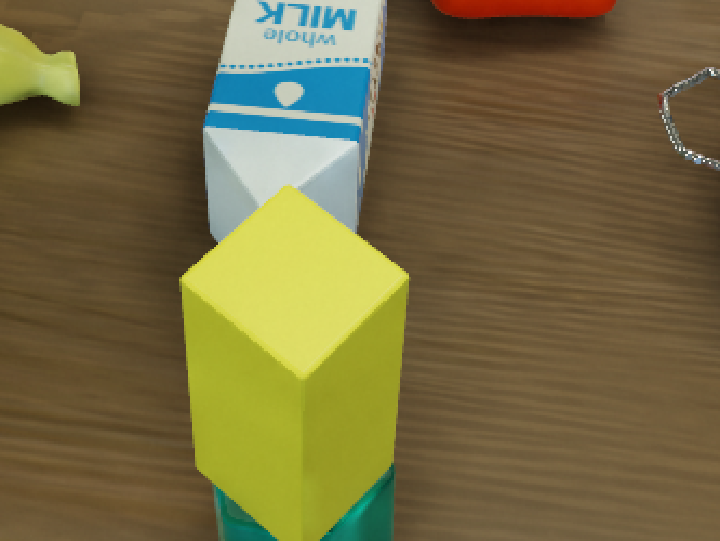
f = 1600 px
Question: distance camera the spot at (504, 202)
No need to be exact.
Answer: 17 inches.

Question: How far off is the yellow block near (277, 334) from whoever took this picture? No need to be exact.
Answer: 11 inches.

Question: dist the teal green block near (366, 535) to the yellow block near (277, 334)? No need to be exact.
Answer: 3 inches.

